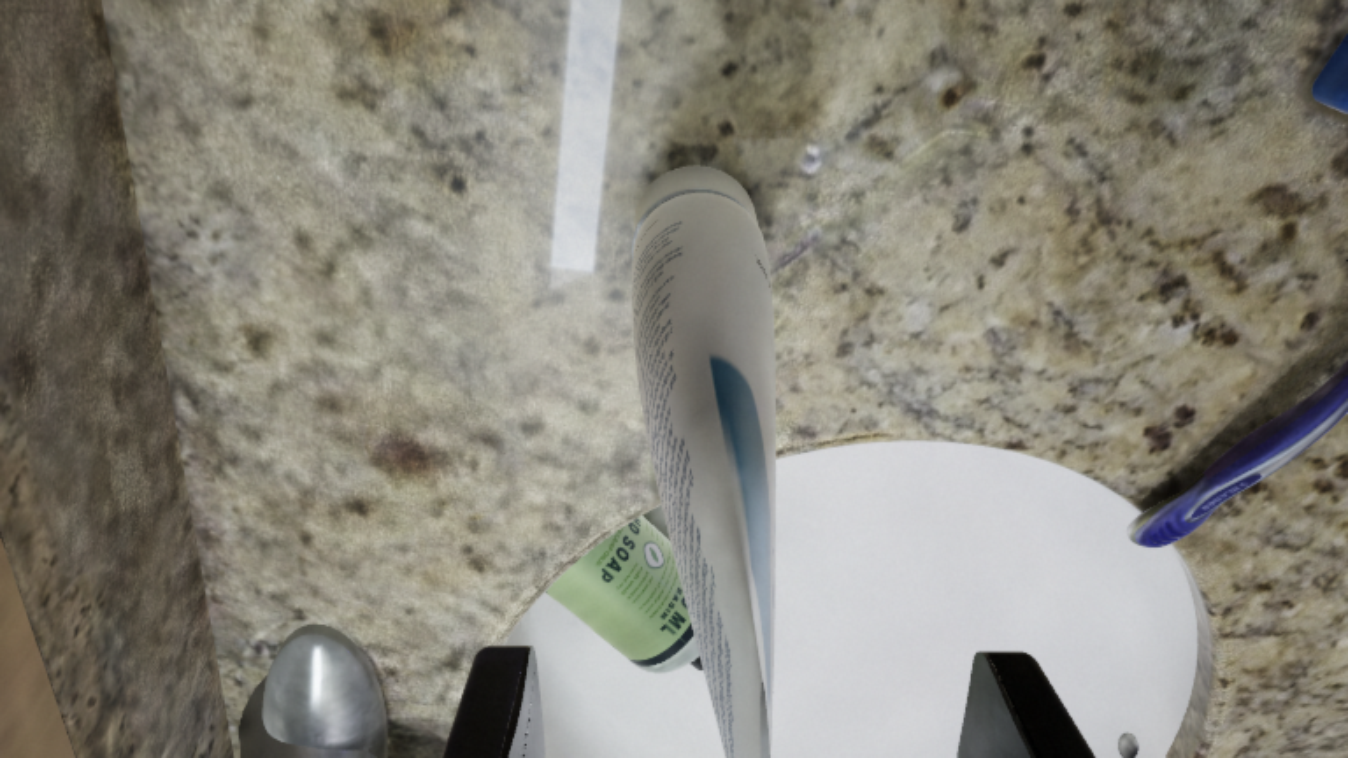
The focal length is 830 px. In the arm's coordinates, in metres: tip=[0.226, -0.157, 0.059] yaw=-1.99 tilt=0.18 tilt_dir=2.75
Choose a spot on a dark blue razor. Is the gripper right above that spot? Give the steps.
Dark blue razor: pixel (1289, 430)
Where the gripper would land: (707, 253)
Error right in the image ≈ 0.189 m
Error up in the image ≈ -0.063 m
Image right, in the arm's axes = (cos(yaw), sin(yaw)) = (cos(-1.99), sin(-1.99)) = (-0.407, -0.913)
Image up, in the arm's axes = (-sin(yaw), cos(yaw)) = (0.913, -0.407)
Move = error right * image right + error up * image up = 0.189 * (-0.407, -0.913) + (-0.063) * (0.913, -0.407) = (-0.134, -0.147) m
Goal = tip + move = (0.226, -0.157) + (-0.134, -0.147) = (0.092, -0.304) m
Length of the move = sqrt((-0.134)^2 + (-0.147)^2) = 0.199 m
Lined up (within 0.02 m)? 0.199 >= 0.02, so no
